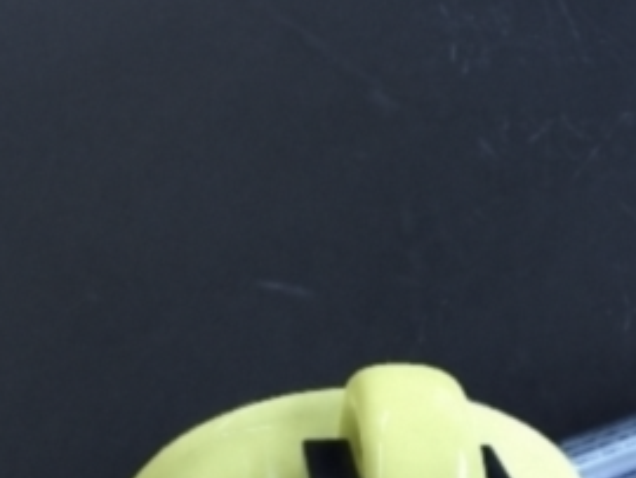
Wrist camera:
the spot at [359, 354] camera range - 342 millimeters
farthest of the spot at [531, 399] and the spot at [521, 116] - the spot at [521, 116]
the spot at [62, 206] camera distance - 373 millimeters
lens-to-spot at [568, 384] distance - 342 millimeters
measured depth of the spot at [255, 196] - 383 millimeters
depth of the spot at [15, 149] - 389 millimeters
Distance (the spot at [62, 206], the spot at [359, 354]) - 115 millimeters
